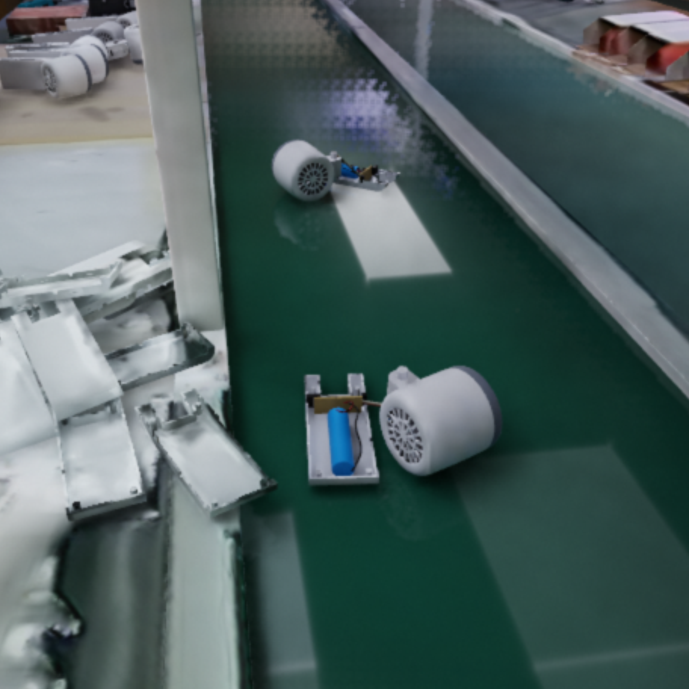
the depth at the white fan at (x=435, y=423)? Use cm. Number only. 40.4
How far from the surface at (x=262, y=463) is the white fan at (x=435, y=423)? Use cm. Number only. 11.3
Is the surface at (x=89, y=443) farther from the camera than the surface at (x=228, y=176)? Nope
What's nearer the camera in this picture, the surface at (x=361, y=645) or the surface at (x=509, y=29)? surface at (x=361, y=645)
